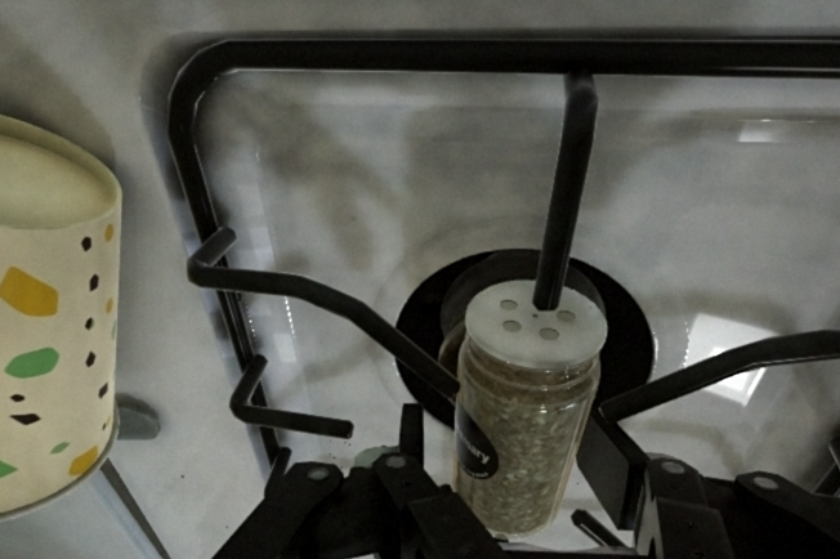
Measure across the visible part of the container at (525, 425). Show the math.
Real size ≈ 3.9 cm
Opposite edges: (455, 430), (578, 449)
Size in pixels = √((578 - 455)² + (449 - 430)²) = 124 px
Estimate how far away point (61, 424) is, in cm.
16.1
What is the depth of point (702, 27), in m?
0.10
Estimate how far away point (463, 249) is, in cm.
17.1
